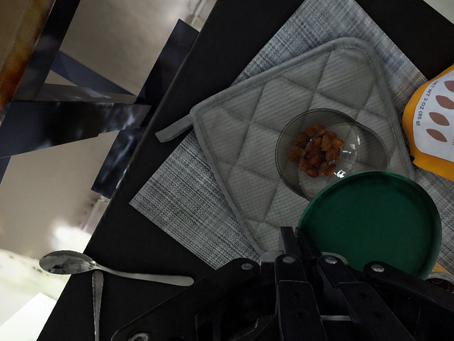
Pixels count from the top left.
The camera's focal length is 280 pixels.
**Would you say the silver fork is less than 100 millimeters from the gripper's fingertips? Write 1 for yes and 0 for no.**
0

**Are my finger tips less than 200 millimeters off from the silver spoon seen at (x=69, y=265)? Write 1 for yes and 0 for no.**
0

